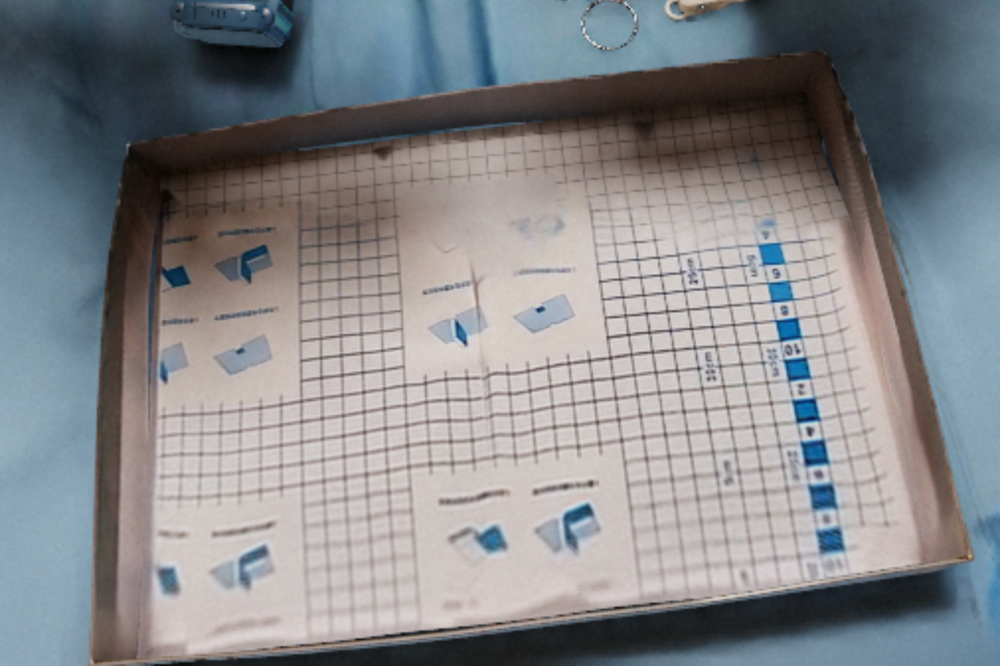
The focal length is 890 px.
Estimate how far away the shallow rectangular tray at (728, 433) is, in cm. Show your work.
Real size ≈ 37.2 cm
Edges: (97, 410), (909, 306)
Size in pixels = √((909 - 97)² + (410 - 306)²) = 819 px
Distance from the camera = focal length · real size / size in pixels = 890 · 37.2 / 819 = 40.4 cm
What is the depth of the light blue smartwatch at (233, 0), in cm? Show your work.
Real size ≈ 5.8 cm
Edges: (173, 0), (294, 0)
Size in pixels = 294 - 173 = 121 px
Distance from the camera = focal length · real size / size in pixels = 890 · 5.8 / 121 = 42.7 cm
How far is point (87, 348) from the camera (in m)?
0.44
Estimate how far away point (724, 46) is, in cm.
47.4
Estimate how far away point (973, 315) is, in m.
0.40
